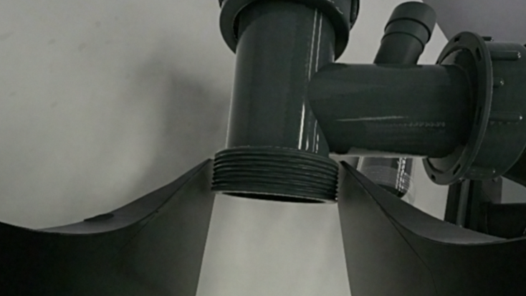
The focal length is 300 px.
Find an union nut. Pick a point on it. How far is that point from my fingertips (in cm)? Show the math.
Where the fingertips would meet: pixel (275, 152), depth ≈ 14.2 cm
Union nut: pixel (496, 70), depth ≈ 11.3 cm
Forward = object depth − fingertip depth = 11.3 − 14.2 = -2.9 cm
Right of the fingertips ≈ 8.2 cm
Down from the fingertips ≈ -2.9 cm
Distance = √(forward² + right² + down²) = √((-2.9)² + 8.2² + (-2.9)²) = 9.2 cm
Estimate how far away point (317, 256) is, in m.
0.262
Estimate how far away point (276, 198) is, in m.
0.163
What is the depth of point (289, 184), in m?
0.112
